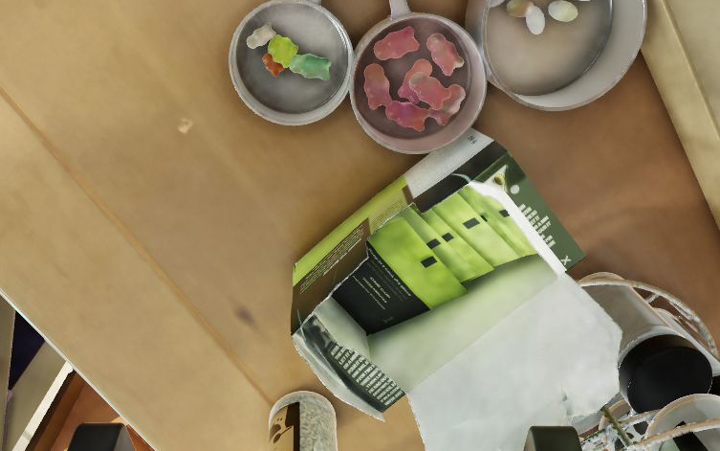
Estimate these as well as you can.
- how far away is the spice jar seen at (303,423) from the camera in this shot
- about 40 cm
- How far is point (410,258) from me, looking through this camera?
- about 37 cm
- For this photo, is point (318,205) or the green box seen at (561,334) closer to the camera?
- the green box seen at (561,334)
